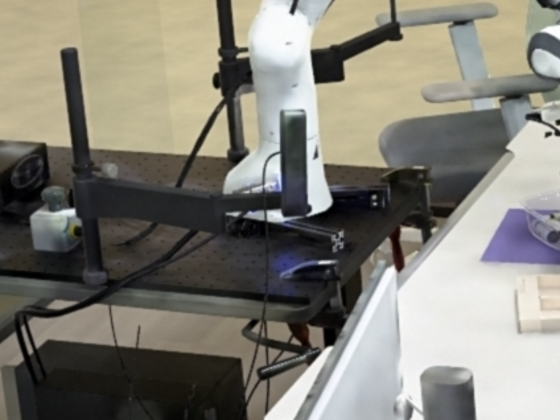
**Question:** Camera distance of the black box at (x=24, y=165)? Tell me briefly.
**Answer:** 3.97 m, roughly.

**Question:** Estimate the distance from the camera to the spot at pixel (x=36, y=208). Tell me briefly.
**Answer:** About 3.92 m.

**Question:** how far apart the spot at pixel (x=226, y=395) and the black box at (x=24, y=165)
Tell me briefly.
**Answer:** About 0.61 m, straight-line.

**Question:** The spot at pixel (x=432, y=16) — depth? Tell me briefly.
**Answer:** Approximately 5.26 m.

**Question:** What distance separates the spot at pixel (x=526, y=403) from the camera? Tell me briefly.
**Answer:** It's roughly 3.10 m from the lens.

**Question:** What's farther from the viewpoint: the spot at pixel (x=437, y=176) or the spot at pixel (x=264, y=36)? Tell me briefly.
**Answer:** The spot at pixel (x=437, y=176) is the more distant one.

**Question:** how far between the spot at pixel (x=264, y=36) and the spot at pixel (x=526, y=403)
Tell me briefly.
**Answer:** It comes to 0.83 m.

**Question:** How much distance lies between the spot at pixel (x=437, y=176) and the spot at pixel (x=297, y=1), point to point? Tell me briefly.
**Answer:** Around 1.40 m.

